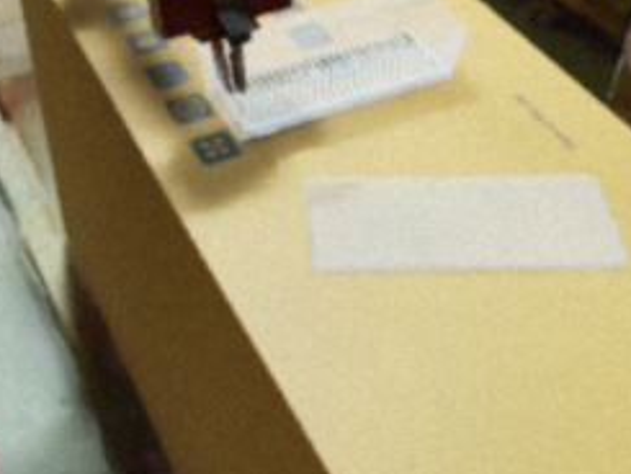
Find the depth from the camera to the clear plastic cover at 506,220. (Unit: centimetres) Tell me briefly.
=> It's 97.8 cm away.
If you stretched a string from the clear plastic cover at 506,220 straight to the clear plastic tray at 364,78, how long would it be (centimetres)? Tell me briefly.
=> Roughly 21.8 cm.
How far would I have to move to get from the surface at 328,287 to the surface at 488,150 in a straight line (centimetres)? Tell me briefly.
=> The distance is about 25.6 cm.
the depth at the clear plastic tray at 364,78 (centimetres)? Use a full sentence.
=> The camera is 106.5 cm from the clear plastic tray at 364,78.
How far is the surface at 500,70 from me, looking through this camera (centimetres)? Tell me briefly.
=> The depth is 114.9 cm.
